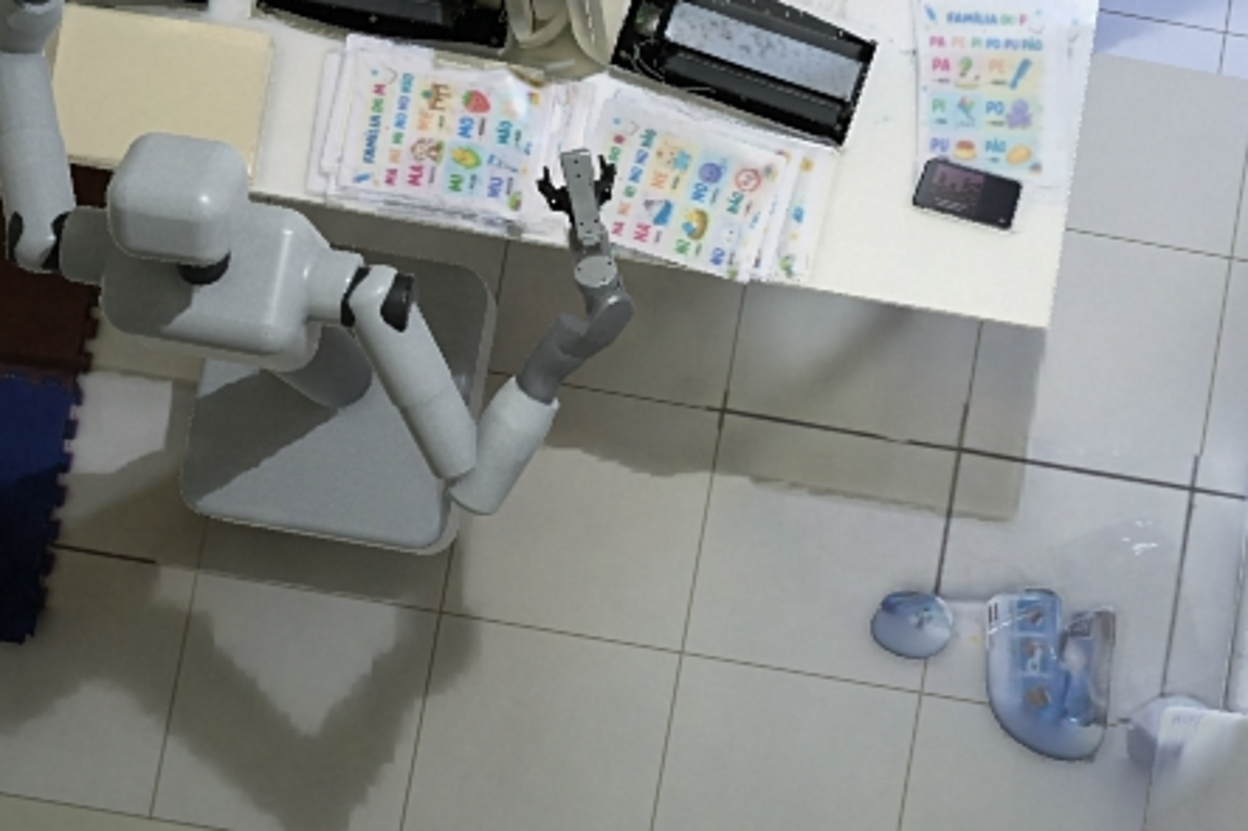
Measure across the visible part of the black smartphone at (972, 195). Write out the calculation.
Real span ≈ 16.0 cm
Opposite edges: (918, 180), (1019, 208)
Span in the image = √((1019 - 918)² + (208 - 180)²) = 105 px
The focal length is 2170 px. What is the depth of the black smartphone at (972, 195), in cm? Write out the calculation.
Distance from the camera = focal length · real span / span in the image = 2170 · 16.0 / 105 = 330.7 cm
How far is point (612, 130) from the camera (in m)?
3.274
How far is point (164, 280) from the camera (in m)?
2.793
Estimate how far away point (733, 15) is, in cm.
325.9
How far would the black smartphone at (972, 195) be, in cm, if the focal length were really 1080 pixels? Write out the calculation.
Distance from the camera = focal length · real span / span in the image = 1080 · 16.0 / 105 = 164.6 cm
